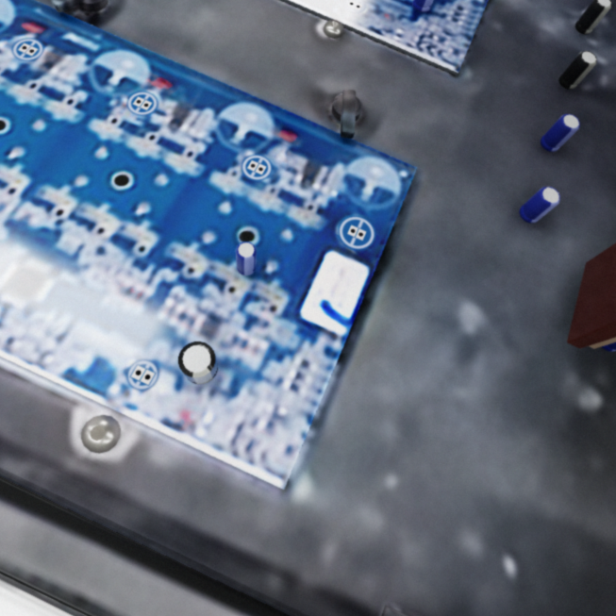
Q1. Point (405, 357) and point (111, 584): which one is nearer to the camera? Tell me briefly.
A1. Point (111, 584) is nearer.

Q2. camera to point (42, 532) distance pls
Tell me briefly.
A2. Close to 93 millimeters.

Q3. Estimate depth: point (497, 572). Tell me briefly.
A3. Looks like 107 millimeters.

